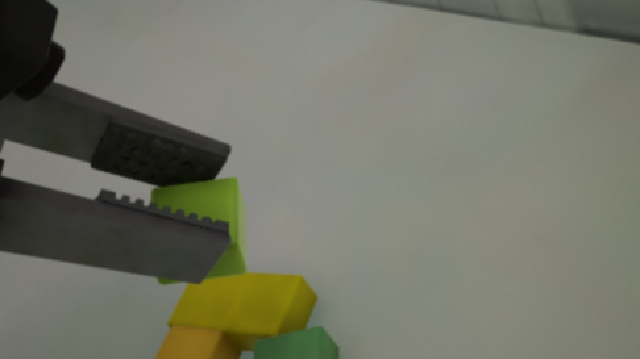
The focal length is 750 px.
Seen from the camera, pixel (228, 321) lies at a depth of 301 millimetres.
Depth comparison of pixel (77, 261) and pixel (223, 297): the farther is pixel (223, 297).
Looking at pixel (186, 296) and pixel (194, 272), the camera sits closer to pixel (194, 272).
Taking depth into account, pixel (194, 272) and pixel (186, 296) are 99 millimetres apart.
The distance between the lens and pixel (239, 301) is 306 millimetres.
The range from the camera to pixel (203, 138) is 240 millimetres.
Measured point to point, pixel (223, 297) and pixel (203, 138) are 95 millimetres apart.
